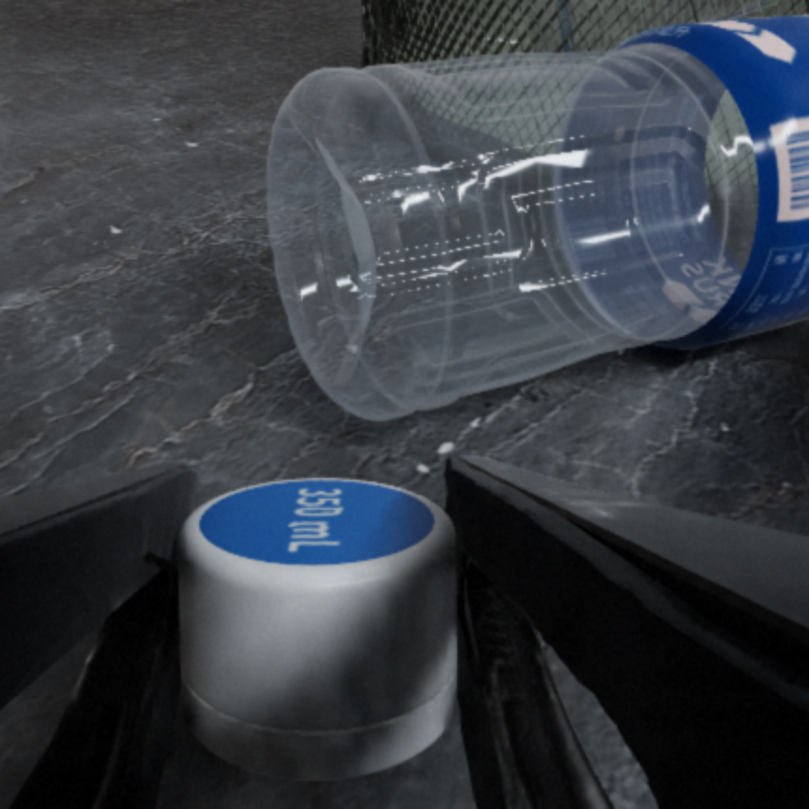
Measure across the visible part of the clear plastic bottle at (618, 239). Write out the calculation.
Physical size ≈ 5.6 cm
Opposite edges: (595, 51), (632, 348)
Apparent size = √((632 - 595)² + (348 - 51)²) = 299 px
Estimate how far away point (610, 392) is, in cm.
16.4
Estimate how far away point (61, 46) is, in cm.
32.8
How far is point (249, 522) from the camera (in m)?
0.08
